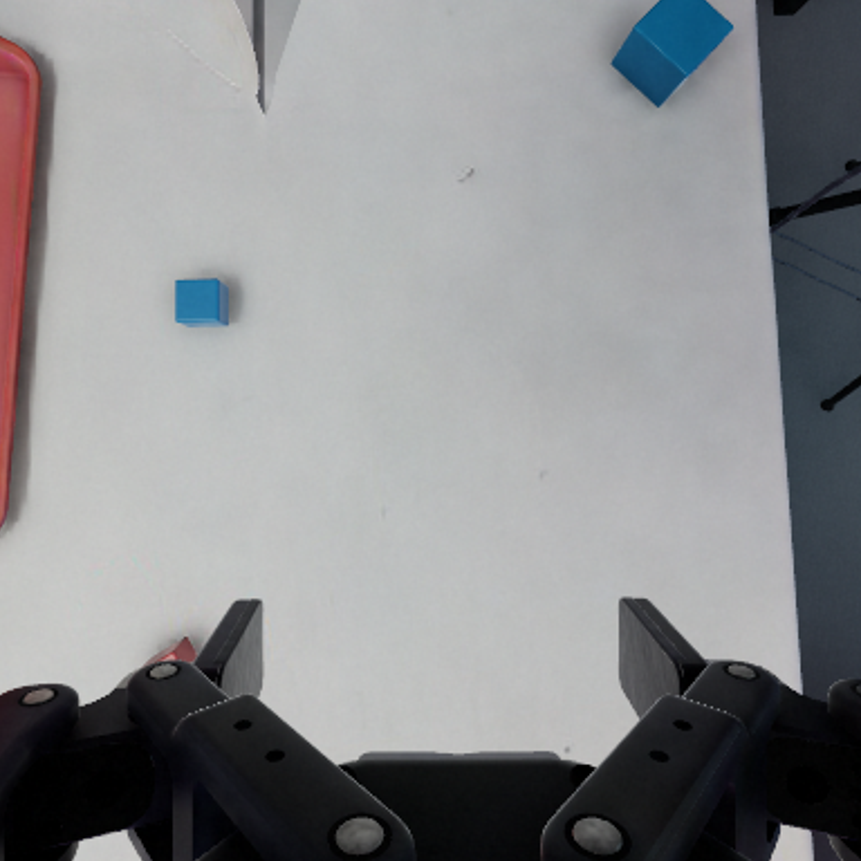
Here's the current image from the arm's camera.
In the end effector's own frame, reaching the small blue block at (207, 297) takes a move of 14.3 centimeters left, 10.4 centimeters up and 26.6 centimeters forward.
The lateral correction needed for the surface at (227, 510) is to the left.
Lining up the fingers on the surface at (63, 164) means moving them 25.8 centimeters left and 20.3 centimeters up.
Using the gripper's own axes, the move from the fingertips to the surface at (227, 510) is 13.5 centimeters left, 4.3 centimeters down and 28.4 centimeters forward.
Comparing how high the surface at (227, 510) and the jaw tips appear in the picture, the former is higher.
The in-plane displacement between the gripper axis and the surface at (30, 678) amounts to 26.4 centimeters left and 15.3 centimeters down.
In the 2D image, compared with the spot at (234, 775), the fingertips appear higher.
